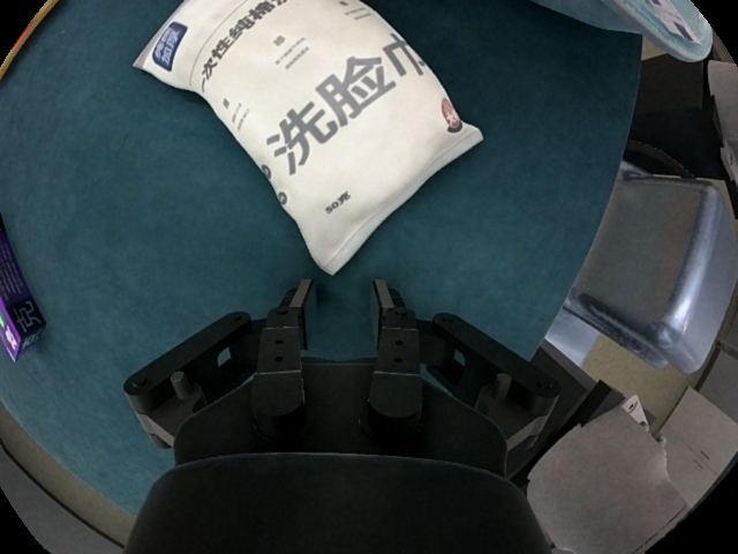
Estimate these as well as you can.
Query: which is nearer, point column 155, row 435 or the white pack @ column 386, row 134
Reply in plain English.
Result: Comparing point column 155, row 435 with the white pack @ column 386, row 134, the nearer to the camera is point column 155, row 435.
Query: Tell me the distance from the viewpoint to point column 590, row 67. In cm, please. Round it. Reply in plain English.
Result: The distance between the lens and point column 590, row 67 is 13 cm.
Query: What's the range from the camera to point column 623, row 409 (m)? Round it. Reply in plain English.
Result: In this image, the depth of point column 623, row 409 is roughly 0.19 m.
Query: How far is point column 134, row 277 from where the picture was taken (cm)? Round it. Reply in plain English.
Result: From the viewpoint of this photo, point column 134, row 277 is 15 cm away.
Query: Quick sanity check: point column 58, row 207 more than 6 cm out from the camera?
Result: yes
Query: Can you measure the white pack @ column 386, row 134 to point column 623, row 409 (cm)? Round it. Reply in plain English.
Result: The estimated distance from point column 623, row 409 to the white pack @ column 386, row 134 is 32 cm.
